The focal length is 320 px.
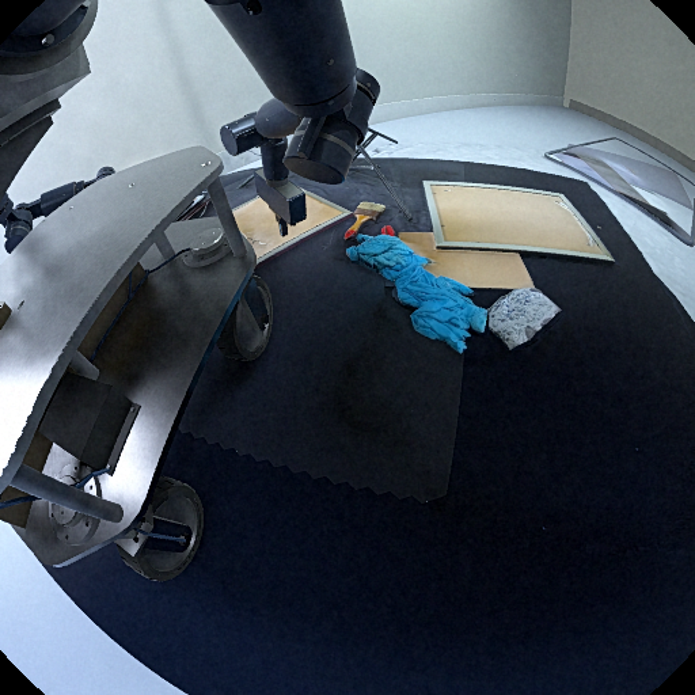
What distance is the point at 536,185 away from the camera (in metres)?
0.984

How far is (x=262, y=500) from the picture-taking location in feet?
1.507

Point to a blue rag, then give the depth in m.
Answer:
(454, 316), 0.614 m

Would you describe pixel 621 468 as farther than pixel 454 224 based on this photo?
No

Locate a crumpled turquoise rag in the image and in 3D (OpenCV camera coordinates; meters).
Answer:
(367, 254), at (0.047, -0.222, 0.735)

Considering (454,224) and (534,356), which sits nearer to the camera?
(534,356)

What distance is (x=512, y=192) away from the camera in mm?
928

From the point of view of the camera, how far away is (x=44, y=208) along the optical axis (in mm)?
498

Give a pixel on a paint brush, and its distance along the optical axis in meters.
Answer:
(375,209), 0.879 meters

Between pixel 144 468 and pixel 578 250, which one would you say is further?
pixel 578 250

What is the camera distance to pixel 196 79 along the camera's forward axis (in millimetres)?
919

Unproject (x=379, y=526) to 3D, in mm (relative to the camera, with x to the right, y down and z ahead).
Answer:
(47, 266, 420)

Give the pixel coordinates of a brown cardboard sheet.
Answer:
(460, 266)

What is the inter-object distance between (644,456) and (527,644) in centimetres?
39.7

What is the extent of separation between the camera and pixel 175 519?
36.5cm

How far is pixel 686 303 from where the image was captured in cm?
57.6

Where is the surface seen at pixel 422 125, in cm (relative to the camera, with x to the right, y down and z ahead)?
(44.1, -129.8, 150.6)

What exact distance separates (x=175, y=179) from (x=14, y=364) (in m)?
0.260

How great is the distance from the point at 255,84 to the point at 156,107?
0.473m

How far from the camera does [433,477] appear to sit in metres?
0.454

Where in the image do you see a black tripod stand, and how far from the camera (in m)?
(363, 151), 0.885 m

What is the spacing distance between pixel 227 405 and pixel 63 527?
1.271 feet
